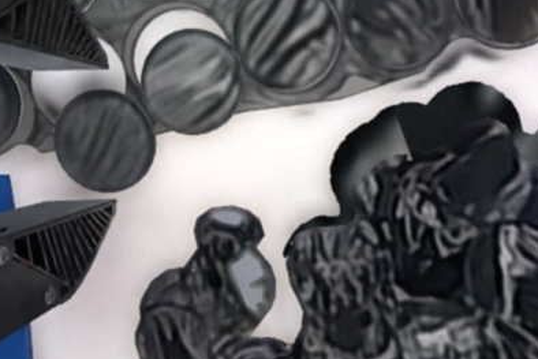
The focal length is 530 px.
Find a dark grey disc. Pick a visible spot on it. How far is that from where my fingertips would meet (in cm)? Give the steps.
Where the fingertips would meet: pixel (84, 151), depth: about 19.1 cm
Dark grey disc: pixel (108, 146), depth: about 20.2 cm
Forward = object depth - fingertip depth = 20.2 - 19.1 = 1.1 cm
Right of the fingertips: about 0.5 cm
Down from the fingertips: about -0.2 cm
Total distance = sqrt(forward^2 + right^2 + down^2) = sqrt(1.1^2 + 0.5^2 + (-0.2)^2) = 1.2 cm
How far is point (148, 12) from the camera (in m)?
0.199
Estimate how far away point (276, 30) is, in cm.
19.6
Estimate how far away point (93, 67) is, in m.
0.178
